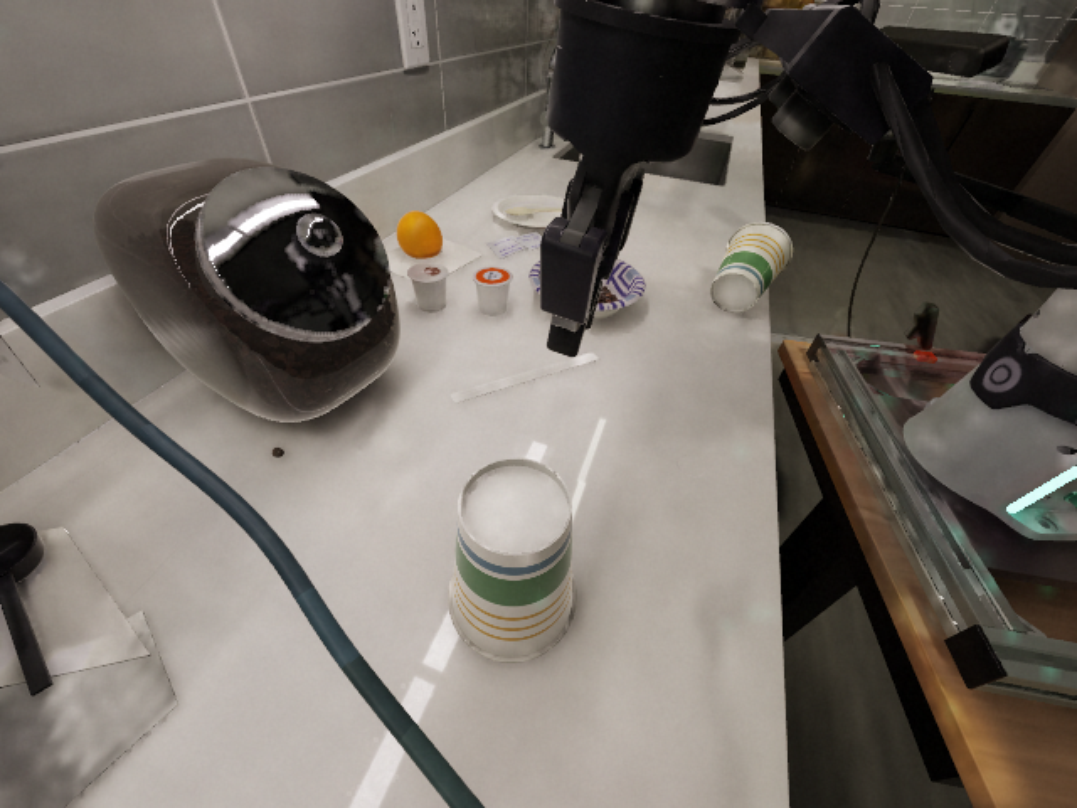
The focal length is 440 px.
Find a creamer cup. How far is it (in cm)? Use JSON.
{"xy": [428, 298], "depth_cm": 53.5}
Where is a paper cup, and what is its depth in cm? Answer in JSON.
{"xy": [737, 278], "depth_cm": 55.9}
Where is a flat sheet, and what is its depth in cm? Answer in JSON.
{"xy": [100, 628], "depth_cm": 27.4}
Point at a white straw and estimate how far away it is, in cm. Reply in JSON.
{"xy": [517, 377], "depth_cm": 46.6}
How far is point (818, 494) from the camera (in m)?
1.449
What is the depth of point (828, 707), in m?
1.013
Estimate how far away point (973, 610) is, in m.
0.367
